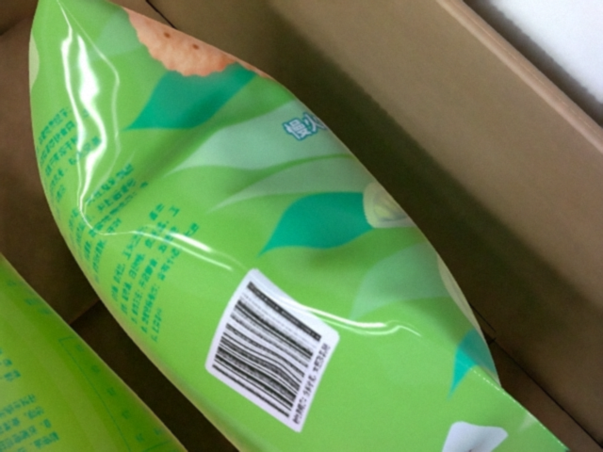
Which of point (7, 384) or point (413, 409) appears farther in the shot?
point (7, 384)

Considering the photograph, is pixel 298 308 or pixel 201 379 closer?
pixel 298 308

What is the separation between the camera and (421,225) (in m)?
0.497

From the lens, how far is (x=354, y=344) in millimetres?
381

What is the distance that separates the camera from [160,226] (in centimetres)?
40.4

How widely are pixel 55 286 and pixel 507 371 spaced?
146 mm

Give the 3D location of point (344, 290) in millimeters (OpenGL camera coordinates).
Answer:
(10, -16, -385)

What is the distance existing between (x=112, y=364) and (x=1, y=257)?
66mm

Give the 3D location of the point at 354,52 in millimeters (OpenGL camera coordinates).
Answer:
(15, 49, -452)

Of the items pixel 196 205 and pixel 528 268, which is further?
pixel 528 268

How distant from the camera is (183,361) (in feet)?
1.375

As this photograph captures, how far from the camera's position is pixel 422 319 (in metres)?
0.374

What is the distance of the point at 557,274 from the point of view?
17.48 inches

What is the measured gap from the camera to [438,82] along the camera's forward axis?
42.4 centimetres

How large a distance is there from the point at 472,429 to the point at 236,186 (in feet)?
0.289

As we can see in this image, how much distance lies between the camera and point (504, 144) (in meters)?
0.418

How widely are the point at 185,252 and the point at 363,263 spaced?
45mm

